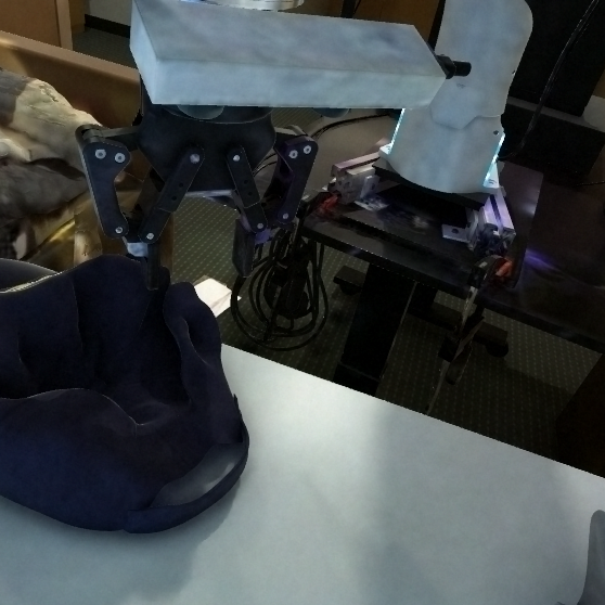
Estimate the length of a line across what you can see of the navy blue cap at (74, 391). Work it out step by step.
Real span ≈ 17.1 cm
Endpoints: (72, 267), (78, 527)
Span in pixels = sqrt((78 - 72)^2 + (527 - 267)^2) = 260 px
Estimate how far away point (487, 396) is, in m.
1.63
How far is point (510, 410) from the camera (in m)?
1.59
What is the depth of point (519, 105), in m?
1.10
